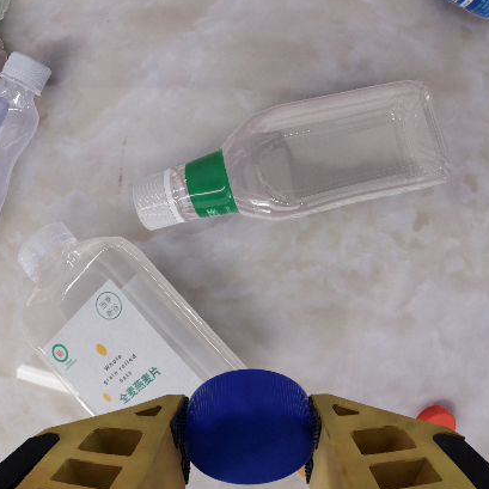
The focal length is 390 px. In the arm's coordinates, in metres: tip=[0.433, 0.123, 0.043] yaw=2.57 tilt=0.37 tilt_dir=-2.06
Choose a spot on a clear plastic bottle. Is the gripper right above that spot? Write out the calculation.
Clear plastic bottle: at (264, 164)
Spot straight below the gripper: (259, 306)
Error right in the picture ≈ 0.004 m
Error up in the picture ≈ 0.076 m
Picture right, in the arm's axes = (cos(yaw), sin(yaw)) = (cos(2.57), sin(2.57)) = (-0.841, 0.541)
Picture up, in the arm's axes = (-sin(yaw), cos(yaw)) = (-0.541, -0.841)
Move = error right × picture right + error up × picture up = 0.004 × (-0.841, 0.541) + 0.076 × (-0.541, -0.841) = (-0.044, -0.062) m
Goal = tip + move = (0.433, 0.123) + (-0.044, -0.062) = (0.389, 0.061) m
Length of the move = √((-0.044)² + (-0.062)²) = 0.076 m
Lined up (within 0.02 m)? 0.076 ≥ 0.02, so no
